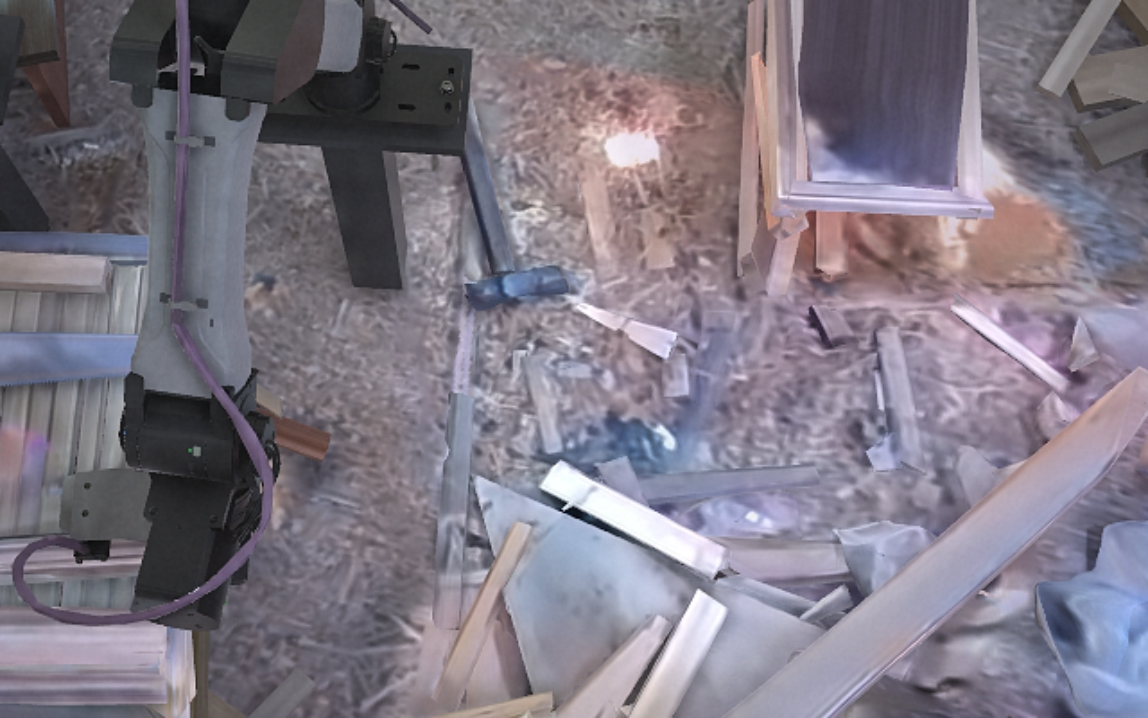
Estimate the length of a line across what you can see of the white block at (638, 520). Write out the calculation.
Physical size ≈ 22.4 cm
Edges: (545, 471), (727, 568)
Apparent size = √((727 - 545)² + (568 - 471)²) = 206 px
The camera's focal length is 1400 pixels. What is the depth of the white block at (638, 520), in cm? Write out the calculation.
Distance = focal length · physical size / apparent size = 1400 · 22.4 / 206 = 152.2 cm
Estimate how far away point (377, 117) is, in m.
1.19
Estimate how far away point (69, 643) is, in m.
1.04
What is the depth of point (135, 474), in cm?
99.4
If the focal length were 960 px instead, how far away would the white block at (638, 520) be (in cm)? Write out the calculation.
Distance = focal length · physical size / apparent size = 960 · 22.4 / 206 = 104.4 cm
